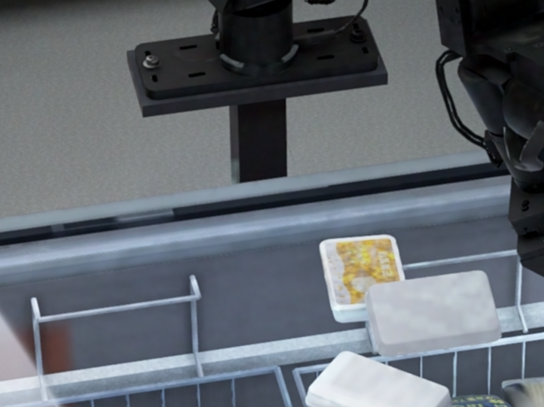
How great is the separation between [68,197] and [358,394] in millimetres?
1540

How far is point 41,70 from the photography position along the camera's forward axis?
12.949 ft

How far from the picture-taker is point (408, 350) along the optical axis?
2.295 m

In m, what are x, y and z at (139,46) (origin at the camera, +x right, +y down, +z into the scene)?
(-0.112, -0.133, 2.560)

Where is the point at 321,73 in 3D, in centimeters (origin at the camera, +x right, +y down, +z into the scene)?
(4.1, -10.9, 253.4)

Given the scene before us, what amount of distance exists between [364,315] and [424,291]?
0.168ft

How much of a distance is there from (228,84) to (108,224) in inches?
6.56

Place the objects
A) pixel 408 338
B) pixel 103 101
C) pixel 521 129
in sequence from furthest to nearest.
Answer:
pixel 103 101 → pixel 408 338 → pixel 521 129

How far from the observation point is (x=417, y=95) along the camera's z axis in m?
3.892

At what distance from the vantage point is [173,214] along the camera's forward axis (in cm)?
246.1

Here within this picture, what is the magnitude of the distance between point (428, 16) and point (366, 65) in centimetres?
150.0

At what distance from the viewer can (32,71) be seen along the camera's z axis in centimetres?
394.6

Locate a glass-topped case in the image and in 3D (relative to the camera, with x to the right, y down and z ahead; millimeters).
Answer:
(291,185), at (16, -15, 2486)

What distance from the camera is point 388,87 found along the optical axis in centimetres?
390.6

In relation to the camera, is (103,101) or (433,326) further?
(103,101)

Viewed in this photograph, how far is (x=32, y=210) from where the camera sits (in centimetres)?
372.1

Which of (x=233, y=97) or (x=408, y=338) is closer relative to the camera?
(x=408, y=338)

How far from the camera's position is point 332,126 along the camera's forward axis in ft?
12.610
